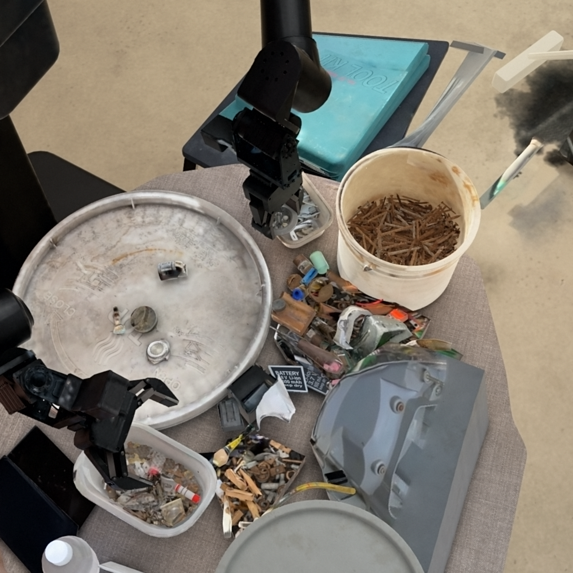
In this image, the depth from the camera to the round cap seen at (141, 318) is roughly 4.6 ft.
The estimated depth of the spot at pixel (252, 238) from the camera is 4.8 ft.
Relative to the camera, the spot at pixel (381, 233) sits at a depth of 4.6 ft.
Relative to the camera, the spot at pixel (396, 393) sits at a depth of 4.2 ft.
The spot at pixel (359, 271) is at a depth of 4.4 ft.
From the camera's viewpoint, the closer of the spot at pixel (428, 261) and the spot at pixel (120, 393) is the spot at pixel (120, 393).
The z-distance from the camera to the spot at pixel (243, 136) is 4.1 ft.
